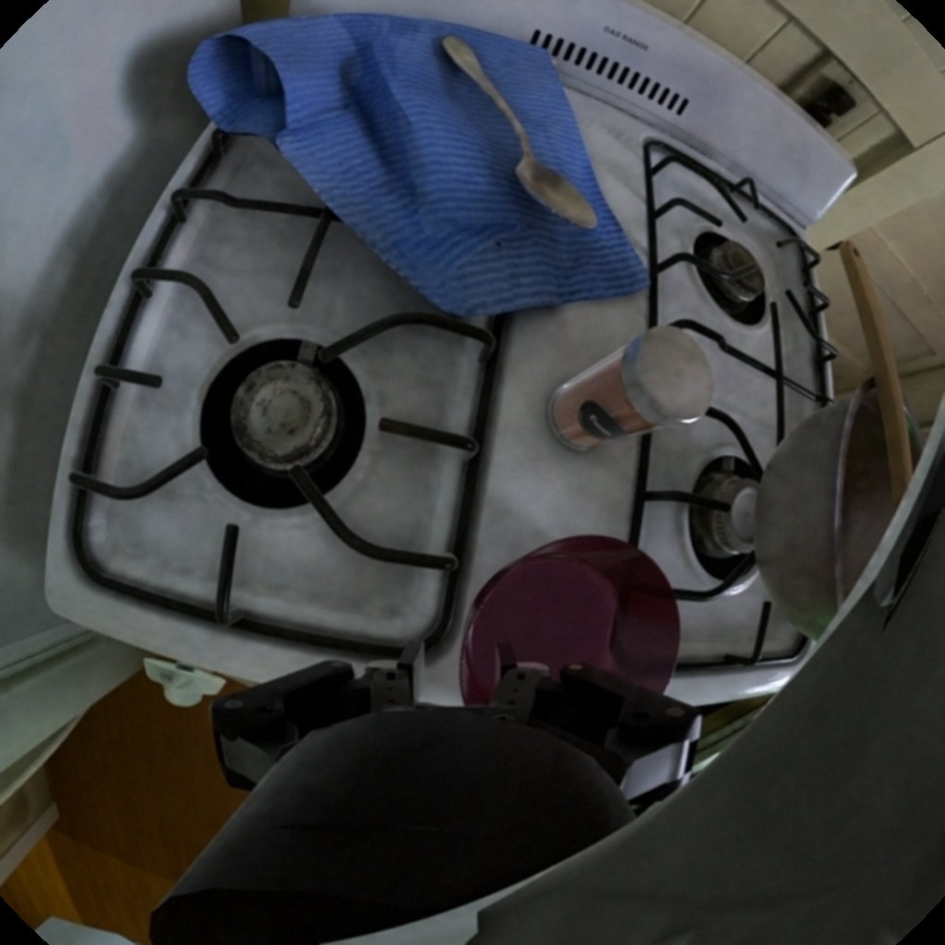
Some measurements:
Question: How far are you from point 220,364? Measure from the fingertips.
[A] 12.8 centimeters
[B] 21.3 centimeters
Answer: B

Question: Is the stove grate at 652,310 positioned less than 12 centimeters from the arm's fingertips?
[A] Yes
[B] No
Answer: B

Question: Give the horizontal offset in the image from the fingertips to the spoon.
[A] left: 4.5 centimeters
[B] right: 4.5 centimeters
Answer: B

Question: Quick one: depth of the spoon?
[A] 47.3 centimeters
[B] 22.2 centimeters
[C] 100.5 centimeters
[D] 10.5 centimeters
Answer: B

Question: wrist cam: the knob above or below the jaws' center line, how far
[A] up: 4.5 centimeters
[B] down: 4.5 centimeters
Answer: B

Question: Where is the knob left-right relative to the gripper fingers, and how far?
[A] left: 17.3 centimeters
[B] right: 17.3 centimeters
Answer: A

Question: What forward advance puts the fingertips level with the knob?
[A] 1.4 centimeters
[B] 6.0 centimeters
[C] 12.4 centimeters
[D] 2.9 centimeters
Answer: D

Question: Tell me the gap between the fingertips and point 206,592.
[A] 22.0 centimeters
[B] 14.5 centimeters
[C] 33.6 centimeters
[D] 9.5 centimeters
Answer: B

